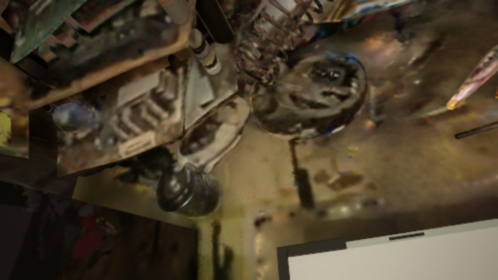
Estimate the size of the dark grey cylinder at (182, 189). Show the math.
Actual span ~ 5.6 cm
Edges: (160, 178), (218, 207)
Span in the image = sqrt((218 - 160)**2 + (207 - 178)**2) = 65 px
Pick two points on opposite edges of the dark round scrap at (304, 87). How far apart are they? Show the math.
Actual span ~ 10.1 cm
Edges: (252, 39), (345, 126)
Span in the image = sqrt((345 - 252)**2 + (126 - 39)**2) = 127 px
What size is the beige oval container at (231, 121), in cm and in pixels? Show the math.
Actual span ~ 7.4 cm
Edges: (190, 163), (244, 101)
Span in the image = sqrt((244 - 190)**2 + (163 - 101)**2) = 82 px
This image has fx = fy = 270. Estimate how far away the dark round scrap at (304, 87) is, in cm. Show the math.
Distance from the camera = focal length * actual span / span in the image = 270 * 10.1 / 127 = 21.5 cm
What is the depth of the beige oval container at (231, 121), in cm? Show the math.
Distance from the camera = focal length * actual span / span in the image = 270 * 7.4 / 82 = 24.4 cm
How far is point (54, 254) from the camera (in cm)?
13.5
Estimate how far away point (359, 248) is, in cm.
13.9
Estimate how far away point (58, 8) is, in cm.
16.2
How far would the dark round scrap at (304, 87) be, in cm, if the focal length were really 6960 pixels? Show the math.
Distance from the camera = focal length * actual span / span in the image = 6960 * 10.1 / 127 = 553.5 cm
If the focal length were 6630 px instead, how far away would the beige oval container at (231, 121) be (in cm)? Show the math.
Distance from the camera = focal length * actual span / span in the image = 6630 * 7.4 / 82 = 598.3 cm
